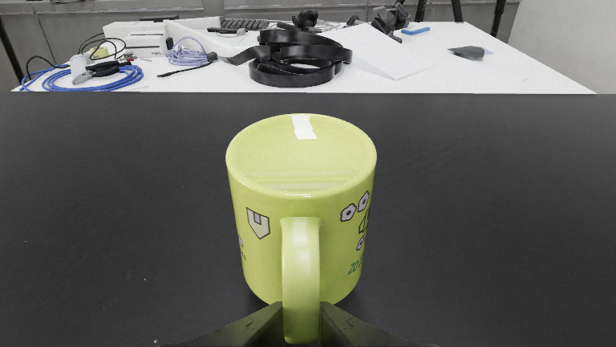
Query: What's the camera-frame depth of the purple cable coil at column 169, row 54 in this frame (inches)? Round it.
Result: 37 inches
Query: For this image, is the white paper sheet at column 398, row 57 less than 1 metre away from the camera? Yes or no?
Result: yes
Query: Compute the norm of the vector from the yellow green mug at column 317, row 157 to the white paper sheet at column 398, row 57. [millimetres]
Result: 760 millimetres
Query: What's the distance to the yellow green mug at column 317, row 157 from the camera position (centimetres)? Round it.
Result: 19 centimetres
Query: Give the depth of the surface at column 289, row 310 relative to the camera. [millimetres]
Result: 154 millimetres
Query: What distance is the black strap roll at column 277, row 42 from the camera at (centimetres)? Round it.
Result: 75 centimetres
